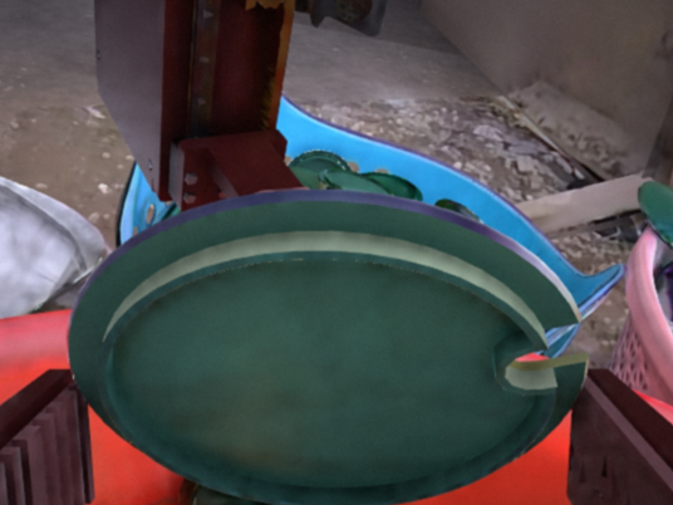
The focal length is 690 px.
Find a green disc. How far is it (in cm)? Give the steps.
Location: (275, 327)
Edges: (66, 349), (548, 349)
Span in pixels = 548 - 66 = 482 px
Real span ≈ 6.7 cm
Depth = focal length × real span / span in pixels = 690 × 6.7 / 482 = 9.6 cm
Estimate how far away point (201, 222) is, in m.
0.082
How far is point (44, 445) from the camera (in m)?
0.095
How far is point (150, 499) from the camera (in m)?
0.273
